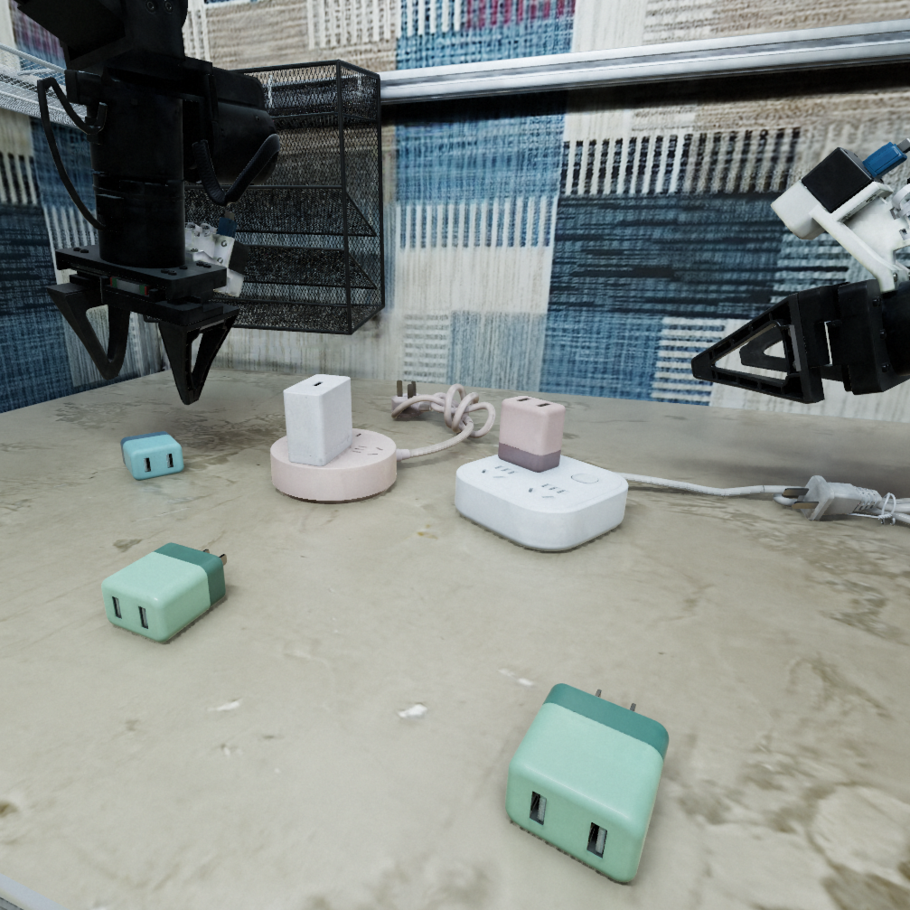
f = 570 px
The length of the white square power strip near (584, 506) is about 11 cm.
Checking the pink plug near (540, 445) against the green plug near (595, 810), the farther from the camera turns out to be the pink plug.
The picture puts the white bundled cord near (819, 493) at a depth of 39 cm.
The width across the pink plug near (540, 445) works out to 4 cm.
